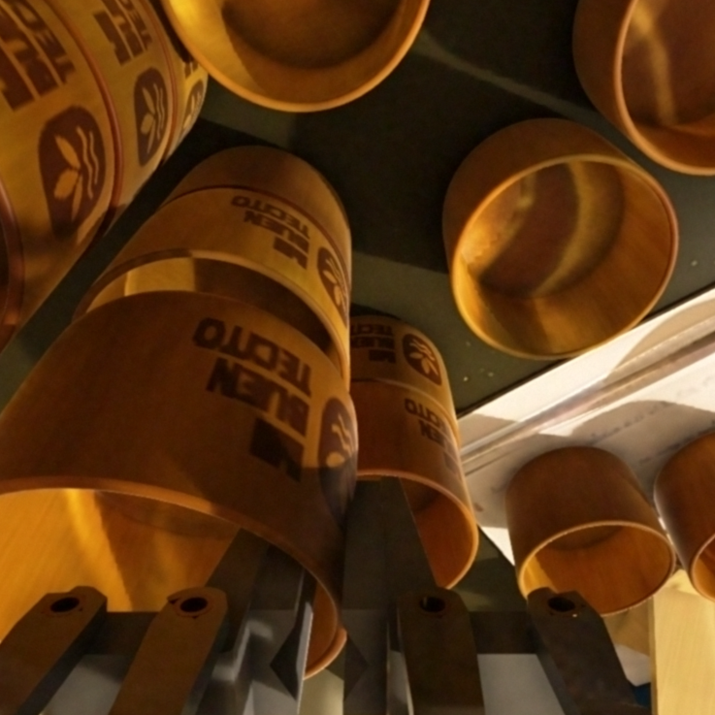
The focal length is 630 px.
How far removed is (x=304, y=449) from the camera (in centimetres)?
12.7

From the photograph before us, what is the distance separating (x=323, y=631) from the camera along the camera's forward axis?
142 millimetres

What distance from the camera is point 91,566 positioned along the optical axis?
0.551 feet

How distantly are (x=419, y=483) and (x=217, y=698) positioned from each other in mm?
208

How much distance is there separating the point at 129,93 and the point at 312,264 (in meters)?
0.069

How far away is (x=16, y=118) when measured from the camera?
0.116 m

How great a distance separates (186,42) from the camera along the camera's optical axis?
7.86 inches

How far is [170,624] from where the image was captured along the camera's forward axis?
8.8cm

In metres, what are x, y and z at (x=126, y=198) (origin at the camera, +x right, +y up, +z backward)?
(-0.064, 0.044, -0.179)

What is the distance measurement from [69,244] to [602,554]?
345mm

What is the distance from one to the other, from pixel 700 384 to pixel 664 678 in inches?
7.09

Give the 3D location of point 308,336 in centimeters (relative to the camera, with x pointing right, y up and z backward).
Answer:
(-1.9, 0.8, -24.6)

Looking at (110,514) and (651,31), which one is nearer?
(110,514)

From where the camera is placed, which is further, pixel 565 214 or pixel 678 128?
pixel 565 214

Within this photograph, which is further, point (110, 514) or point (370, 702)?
point (110, 514)

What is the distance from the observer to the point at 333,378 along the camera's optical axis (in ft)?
0.502

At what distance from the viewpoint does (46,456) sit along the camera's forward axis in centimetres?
10.6

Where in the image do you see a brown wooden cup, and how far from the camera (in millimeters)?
(567, 543), 383 millimeters
